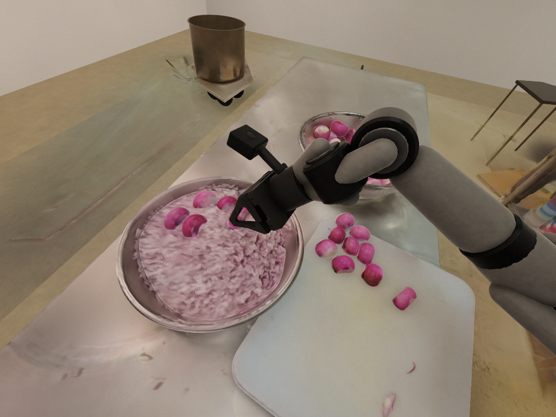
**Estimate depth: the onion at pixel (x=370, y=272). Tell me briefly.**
The camera is 0.497 meters from the onion at pixel (x=370, y=272).

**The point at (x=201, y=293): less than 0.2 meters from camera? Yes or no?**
no

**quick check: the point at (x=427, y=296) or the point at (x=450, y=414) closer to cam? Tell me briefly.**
The point at (x=450, y=414), I think.

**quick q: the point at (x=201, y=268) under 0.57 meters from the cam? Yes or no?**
yes

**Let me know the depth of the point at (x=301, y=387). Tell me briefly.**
Close to 0.377 meters.

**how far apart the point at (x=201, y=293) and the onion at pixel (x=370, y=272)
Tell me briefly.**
0.325 meters or so.

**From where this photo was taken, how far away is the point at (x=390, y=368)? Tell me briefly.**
Its depth is about 0.405 meters.

